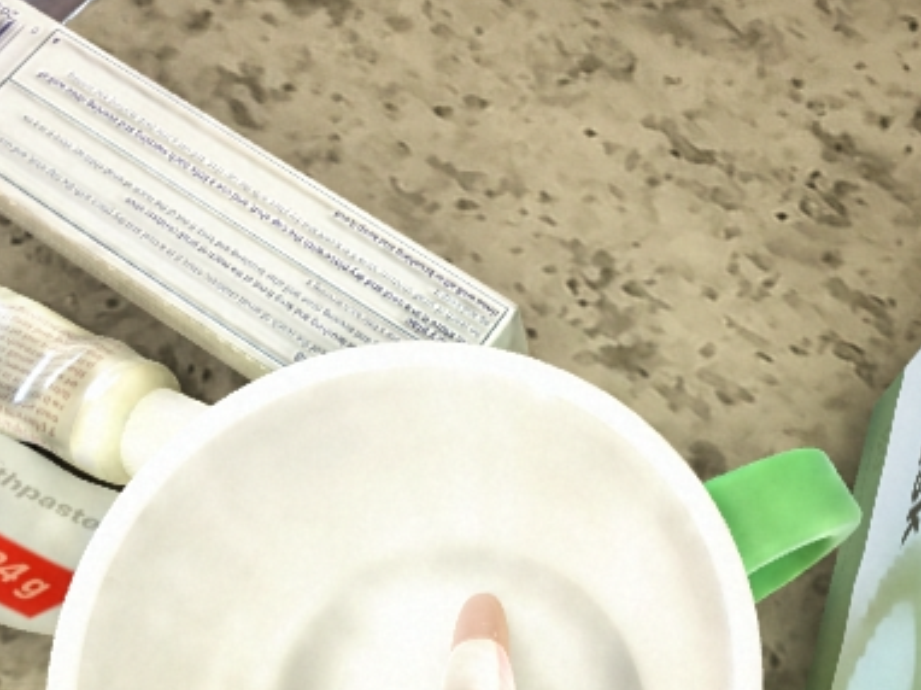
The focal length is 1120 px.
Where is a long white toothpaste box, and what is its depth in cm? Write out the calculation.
Location: (244, 242)
Endpoints: (113, 288), (216, 120)
Span in the image = √((216 − 113)² + (288 − 120)²) = 197 px
True span ≈ 3.8 cm
Distance from the camera = focal length × true span / span in the image = 1120 × 3.8 / 197 = 21.6 cm
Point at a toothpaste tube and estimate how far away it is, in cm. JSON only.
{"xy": [10, 500], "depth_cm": 19.2}
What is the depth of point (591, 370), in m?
0.224
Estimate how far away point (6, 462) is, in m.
0.193
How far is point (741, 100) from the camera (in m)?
0.245
